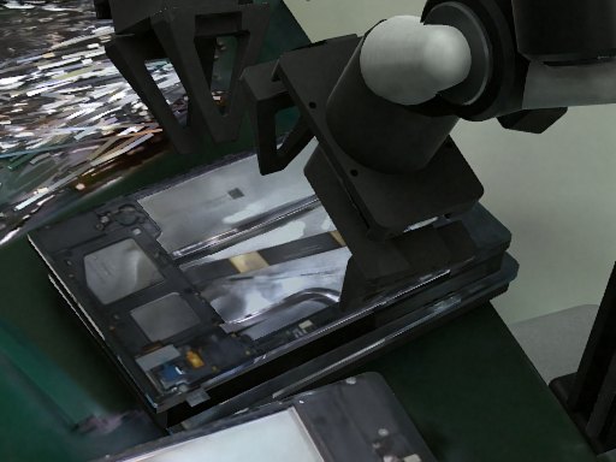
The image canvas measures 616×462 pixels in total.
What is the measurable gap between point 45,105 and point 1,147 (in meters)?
0.051

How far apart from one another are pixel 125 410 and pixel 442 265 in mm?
215

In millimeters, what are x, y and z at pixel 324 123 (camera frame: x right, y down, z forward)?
(8, -50, 637)

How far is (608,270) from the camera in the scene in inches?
76.32

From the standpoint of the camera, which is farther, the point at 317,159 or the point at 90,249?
the point at 90,249

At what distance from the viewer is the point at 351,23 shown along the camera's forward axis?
7.591 feet

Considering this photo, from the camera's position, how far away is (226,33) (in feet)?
2.494

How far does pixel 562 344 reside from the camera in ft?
5.102

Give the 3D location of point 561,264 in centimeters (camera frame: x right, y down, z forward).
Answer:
(35.9, 4.7, 193.9)

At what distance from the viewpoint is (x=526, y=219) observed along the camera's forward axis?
78.73 inches

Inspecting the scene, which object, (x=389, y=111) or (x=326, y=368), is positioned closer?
(x=389, y=111)

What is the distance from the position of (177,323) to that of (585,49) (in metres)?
0.331

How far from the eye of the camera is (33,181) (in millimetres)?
888

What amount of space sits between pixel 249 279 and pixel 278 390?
68 millimetres

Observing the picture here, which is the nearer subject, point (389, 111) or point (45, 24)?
point (389, 111)

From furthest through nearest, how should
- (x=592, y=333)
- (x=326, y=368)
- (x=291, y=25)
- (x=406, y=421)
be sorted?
1. (x=592, y=333)
2. (x=291, y=25)
3. (x=326, y=368)
4. (x=406, y=421)

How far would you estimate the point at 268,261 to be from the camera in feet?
2.603

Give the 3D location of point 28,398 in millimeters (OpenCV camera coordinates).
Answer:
(-156, 93, 761)

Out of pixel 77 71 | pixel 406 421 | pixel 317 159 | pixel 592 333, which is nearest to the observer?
pixel 317 159

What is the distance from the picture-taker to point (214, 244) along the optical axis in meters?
0.799

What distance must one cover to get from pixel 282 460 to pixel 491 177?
56.35 inches

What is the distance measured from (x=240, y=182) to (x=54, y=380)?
0.549ft

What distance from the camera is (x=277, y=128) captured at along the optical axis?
3.108 feet
